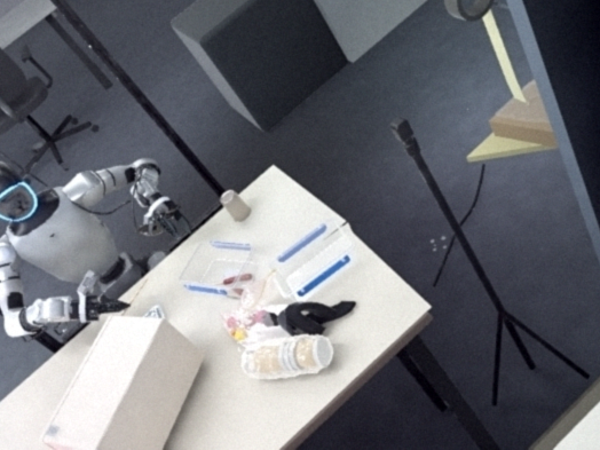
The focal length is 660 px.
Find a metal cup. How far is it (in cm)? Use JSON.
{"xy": [237, 210], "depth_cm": 182.7}
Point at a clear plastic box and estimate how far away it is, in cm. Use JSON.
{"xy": [307, 261], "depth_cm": 161.2}
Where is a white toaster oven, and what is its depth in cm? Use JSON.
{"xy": [145, 377], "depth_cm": 138.5}
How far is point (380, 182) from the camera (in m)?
2.871
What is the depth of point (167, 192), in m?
3.644
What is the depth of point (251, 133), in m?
3.655
